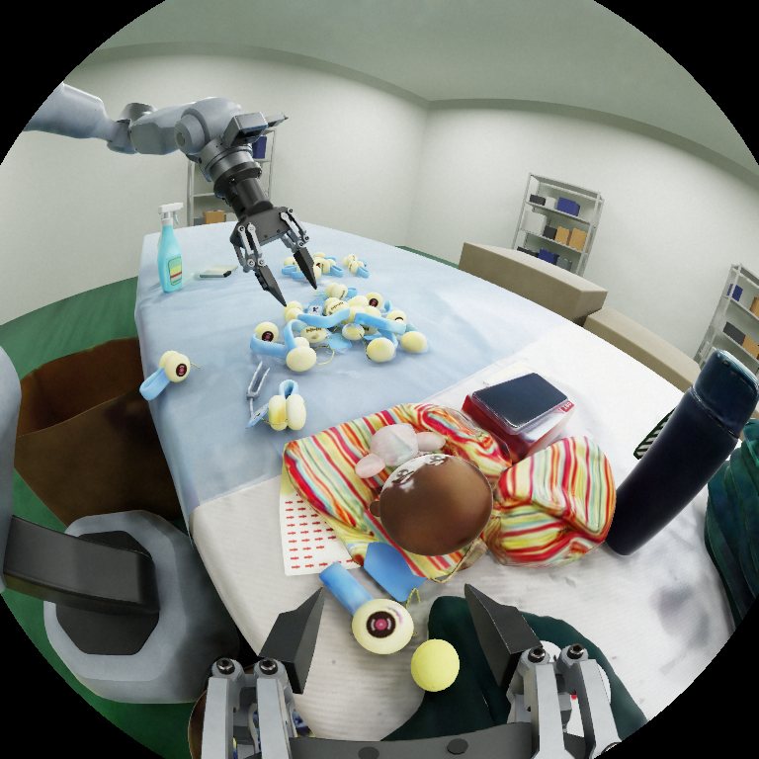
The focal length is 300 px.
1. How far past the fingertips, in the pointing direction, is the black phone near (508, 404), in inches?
8.4 inches
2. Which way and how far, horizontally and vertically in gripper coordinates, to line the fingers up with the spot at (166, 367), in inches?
left by 12.4 inches, up by 5.5 inches
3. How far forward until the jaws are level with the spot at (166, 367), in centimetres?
22.6 centimetres
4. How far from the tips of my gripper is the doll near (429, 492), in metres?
0.107 metres
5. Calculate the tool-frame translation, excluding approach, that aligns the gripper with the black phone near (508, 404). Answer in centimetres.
right by 14.9 centimetres, up by 8.9 centimetres
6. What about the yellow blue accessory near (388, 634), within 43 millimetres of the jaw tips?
no
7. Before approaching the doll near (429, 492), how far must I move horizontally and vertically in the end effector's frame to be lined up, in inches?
right by 1.2 inches, up by 0.8 inches
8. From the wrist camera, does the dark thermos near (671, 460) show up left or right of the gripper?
right
